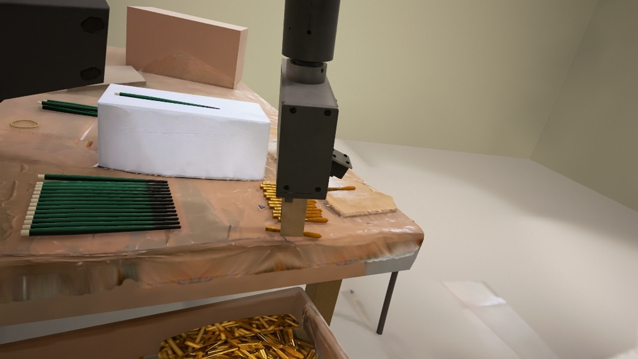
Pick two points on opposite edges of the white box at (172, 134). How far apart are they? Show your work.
Real size ~ 21.5 cm
Opposite edges: (97, 124), (267, 147)
Size in pixels = sqrt((267 - 97)**2 + (147 - 124)**2) = 172 px
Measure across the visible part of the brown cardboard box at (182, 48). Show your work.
Real size ~ 18.4 cm
Opposite edges: (177, 78), (189, 15)
Size in pixels = sqrt((189 - 177)**2 + (78 - 15)**2) = 64 px
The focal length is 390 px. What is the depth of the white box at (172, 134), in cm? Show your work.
Depth = focal length * real size / size in pixels = 390 * 21.5 / 172 = 48.8 cm
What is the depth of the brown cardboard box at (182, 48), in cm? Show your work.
Depth = focal length * real size / size in pixels = 390 * 18.4 / 64 = 112.1 cm
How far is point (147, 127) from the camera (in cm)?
50.3
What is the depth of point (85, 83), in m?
0.116
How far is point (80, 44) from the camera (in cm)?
10.3
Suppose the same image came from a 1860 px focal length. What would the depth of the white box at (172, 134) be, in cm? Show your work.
Depth = focal length * real size / size in pixels = 1860 * 21.5 / 172 = 232.5 cm
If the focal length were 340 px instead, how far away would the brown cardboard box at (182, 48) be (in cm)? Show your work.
Depth = focal length * real size / size in pixels = 340 * 18.4 / 64 = 97.7 cm
